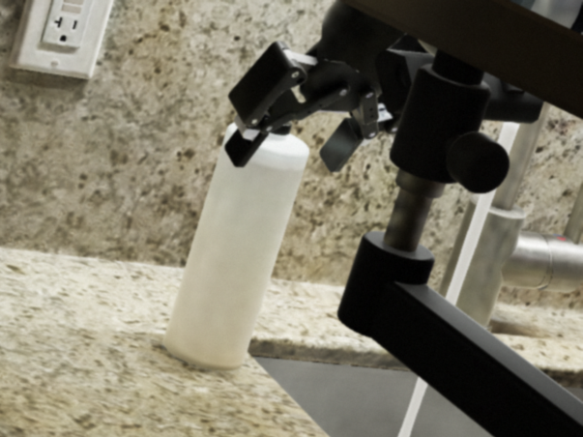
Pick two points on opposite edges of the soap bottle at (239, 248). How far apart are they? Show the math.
Physical size: about 6.2 cm
Endpoints: (195, 235), (276, 260)
Size in the image = sqrt((276 - 195)^2 + (260 - 235)^2) = 85 px
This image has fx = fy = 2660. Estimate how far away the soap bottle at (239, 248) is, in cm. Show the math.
Distance from the camera = focal length * physical size / size in the image = 2660 * 6.2 / 85 = 194.0 cm
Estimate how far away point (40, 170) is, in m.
2.054
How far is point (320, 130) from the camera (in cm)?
214.6
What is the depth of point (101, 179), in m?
2.080
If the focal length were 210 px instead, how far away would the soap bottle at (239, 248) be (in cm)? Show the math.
Distance from the camera = focal length * physical size / size in the image = 210 * 6.2 / 85 = 15.3 cm
